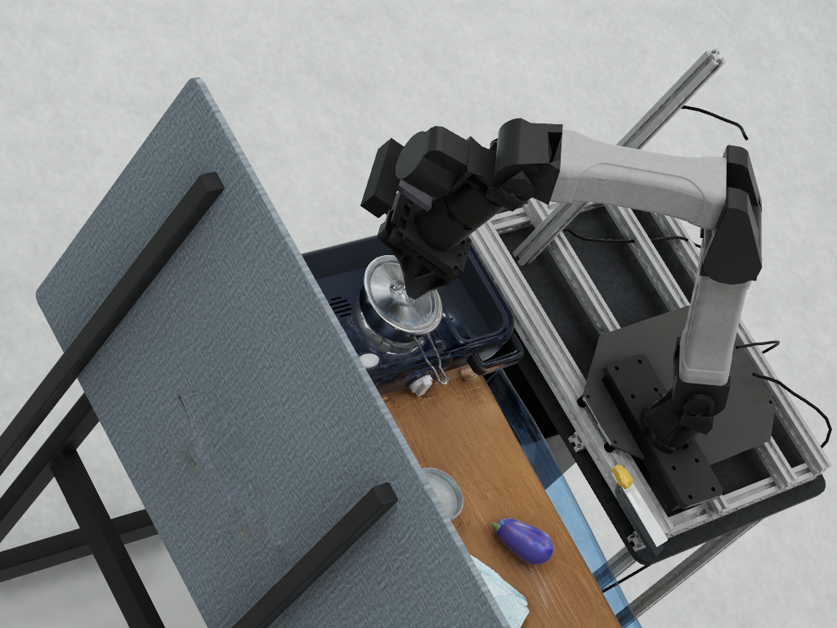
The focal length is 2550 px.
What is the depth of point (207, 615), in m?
2.769
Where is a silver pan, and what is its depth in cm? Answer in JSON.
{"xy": [409, 338], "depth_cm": 288.0}
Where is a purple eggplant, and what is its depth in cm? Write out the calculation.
Position in the image: (521, 535)
Opposite edges: (497, 521), (550, 557)
Span in pixels = sqrt((550 - 497)**2 + (557 - 521)**2) = 64 px
Physical span ~ 7.1 cm
Distance from the camera = focal length * physical span / span in pixels = 2550 * 7.1 / 64 = 282.9 cm
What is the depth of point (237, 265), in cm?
259.9
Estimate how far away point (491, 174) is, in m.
2.705
